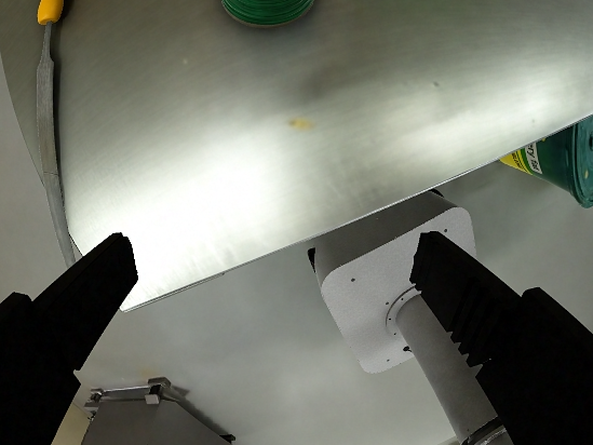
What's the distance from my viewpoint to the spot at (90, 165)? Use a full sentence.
The distance between the lens and the spot at (90, 165) is 15 cm.

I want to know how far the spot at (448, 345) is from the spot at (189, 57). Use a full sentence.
The straight-line distance between the spot at (448, 345) and the spot at (189, 57) is 80 cm.

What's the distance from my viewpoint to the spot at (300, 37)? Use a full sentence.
From where the picture was taken, the spot at (300, 37) is about 14 cm away.

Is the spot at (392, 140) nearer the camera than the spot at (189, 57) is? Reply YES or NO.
NO

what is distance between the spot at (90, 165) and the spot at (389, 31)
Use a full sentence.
distance from the spot at (90, 165) to the spot at (389, 31) is roughly 22 cm

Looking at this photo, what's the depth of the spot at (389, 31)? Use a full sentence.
The distance between the lens and the spot at (389, 31) is 14 cm.

